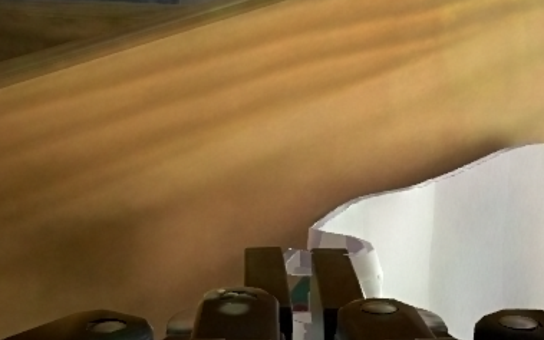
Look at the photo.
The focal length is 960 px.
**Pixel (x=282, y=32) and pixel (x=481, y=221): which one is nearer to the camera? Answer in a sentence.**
Pixel (x=282, y=32) is closer.

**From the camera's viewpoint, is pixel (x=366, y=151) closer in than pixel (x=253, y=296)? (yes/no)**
No.

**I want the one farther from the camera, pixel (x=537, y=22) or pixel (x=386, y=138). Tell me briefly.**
Probably pixel (x=537, y=22).

